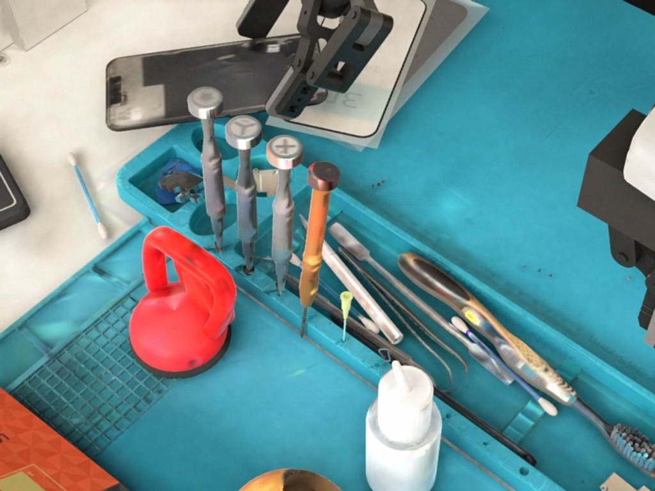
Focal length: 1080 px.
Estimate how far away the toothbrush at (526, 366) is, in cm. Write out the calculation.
Physical size ≈ 1.6 cm
Opposite edges: (520, 375), (537, 354)
Size in the image = √((537 − 520)² + (375 − 354)²) = 27 px
Depth = focal length × physical size ÷ size in the image = 1080 × 1.6 ÷ 27 = 64.0 cm
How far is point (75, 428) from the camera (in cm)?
58.9
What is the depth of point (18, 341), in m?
0.626
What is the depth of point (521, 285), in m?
0.640
